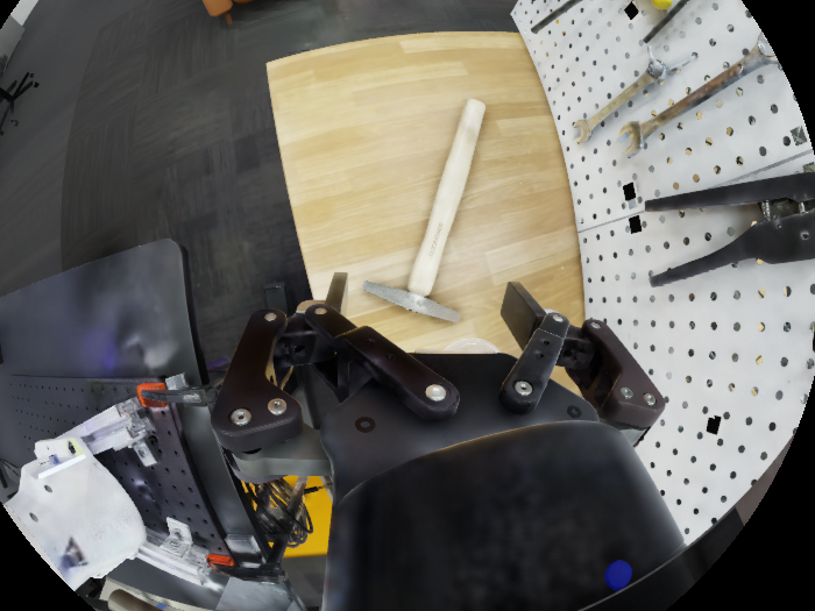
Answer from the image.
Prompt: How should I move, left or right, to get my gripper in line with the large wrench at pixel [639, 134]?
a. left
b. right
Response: b. right

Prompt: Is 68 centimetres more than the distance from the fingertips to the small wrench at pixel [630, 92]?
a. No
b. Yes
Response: b. Yes

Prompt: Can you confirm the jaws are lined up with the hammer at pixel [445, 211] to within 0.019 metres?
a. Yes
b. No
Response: b. No

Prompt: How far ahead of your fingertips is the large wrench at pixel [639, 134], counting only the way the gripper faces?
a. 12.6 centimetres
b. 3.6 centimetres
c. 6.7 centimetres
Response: c. 6.7 centimetres

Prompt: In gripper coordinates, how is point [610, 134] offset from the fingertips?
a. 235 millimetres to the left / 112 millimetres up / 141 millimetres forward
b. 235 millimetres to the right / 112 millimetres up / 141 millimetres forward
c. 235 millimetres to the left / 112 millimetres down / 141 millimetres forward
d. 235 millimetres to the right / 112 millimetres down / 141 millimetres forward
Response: b. 235 millimetres to the right / 112 millimetres up / 141 millimetres forward

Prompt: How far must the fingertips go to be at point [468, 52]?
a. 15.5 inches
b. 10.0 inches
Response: a. 15.5 inches

